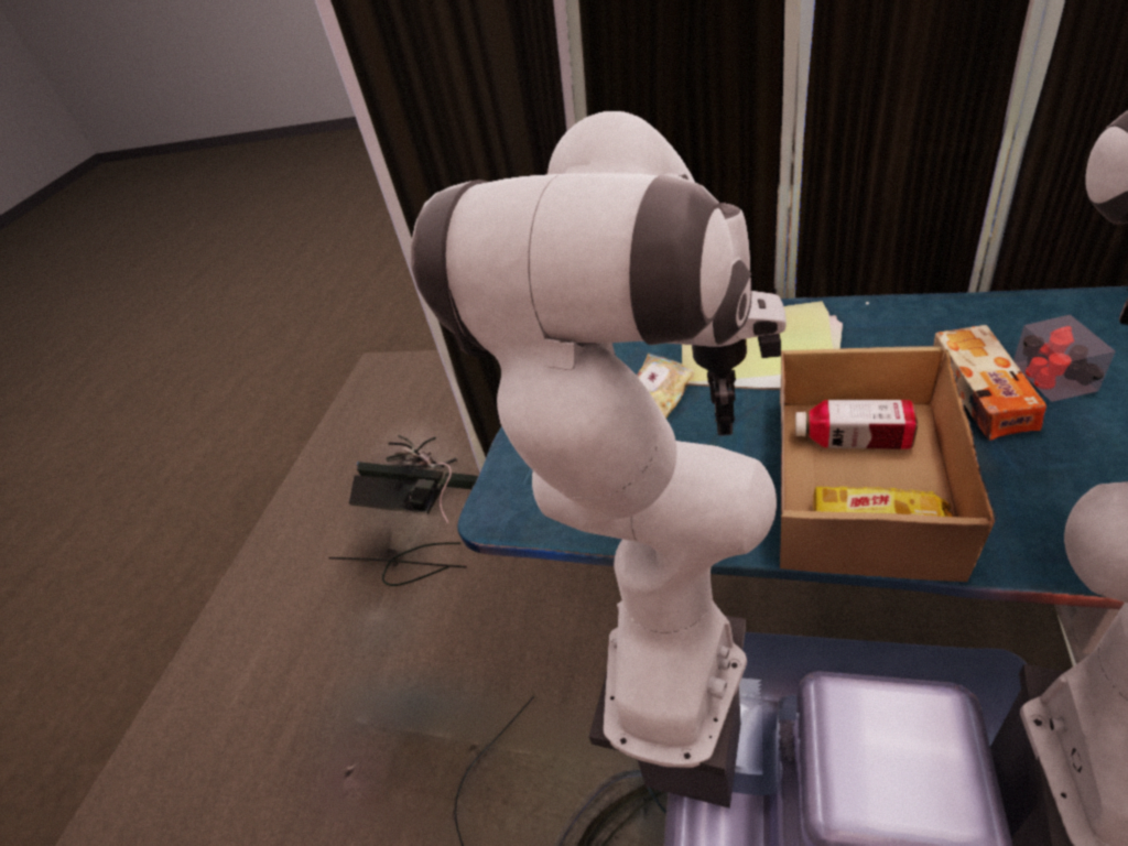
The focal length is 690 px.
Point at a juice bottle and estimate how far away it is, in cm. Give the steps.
Location: (875, 430)
Edge pixels: (861, 400), (861, 448)
Span in the image = 448 - 400 = 48 px
Real span ≈ 8.0 cm
Depth = focal length * real span / span in the image = 690 * 8.0 / 48 = 115.0 cm
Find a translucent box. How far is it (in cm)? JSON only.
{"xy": [1059, 348], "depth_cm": 112.2}
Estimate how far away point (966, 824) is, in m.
0.73
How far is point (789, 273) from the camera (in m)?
1.60
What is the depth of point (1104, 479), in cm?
102.9
